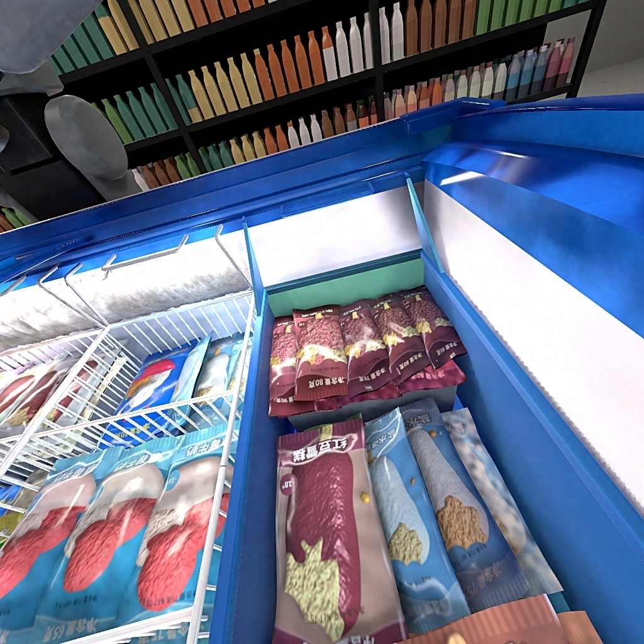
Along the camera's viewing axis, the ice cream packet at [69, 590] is nine inches out.
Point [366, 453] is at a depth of twelve inches.
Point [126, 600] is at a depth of nine inches.
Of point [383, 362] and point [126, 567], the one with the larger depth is point [383, 362].
